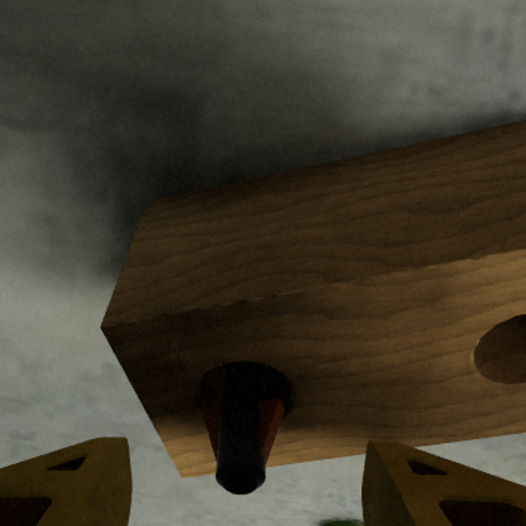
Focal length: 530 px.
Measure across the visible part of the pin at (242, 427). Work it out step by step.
Physical size ~ 1.5 cm
Edge pixels: (202, 416), (275, 436)
Size in the image = sqrt((275 - 202)**2 + (436 - 416)**2) = 76 px
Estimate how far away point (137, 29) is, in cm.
11.6
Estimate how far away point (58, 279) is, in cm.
15.6
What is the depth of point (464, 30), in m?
0.116
